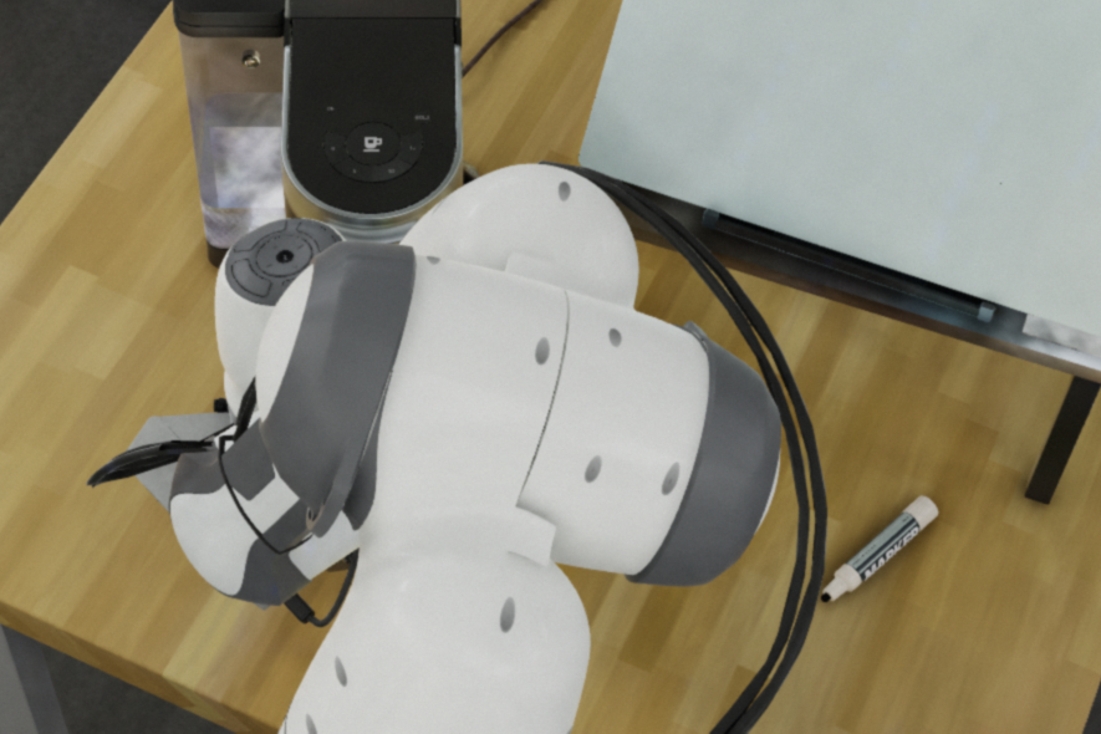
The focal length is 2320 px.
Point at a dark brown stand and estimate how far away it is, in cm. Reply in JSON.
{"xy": [901, 305], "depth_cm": 157.7}
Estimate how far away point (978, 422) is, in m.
1.753
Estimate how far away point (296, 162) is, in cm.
148.8
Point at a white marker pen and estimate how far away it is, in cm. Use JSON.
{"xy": [911, 525], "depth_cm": 167.9}
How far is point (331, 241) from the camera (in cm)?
132.1
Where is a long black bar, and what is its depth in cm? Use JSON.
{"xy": [729, 227], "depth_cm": 159.8}
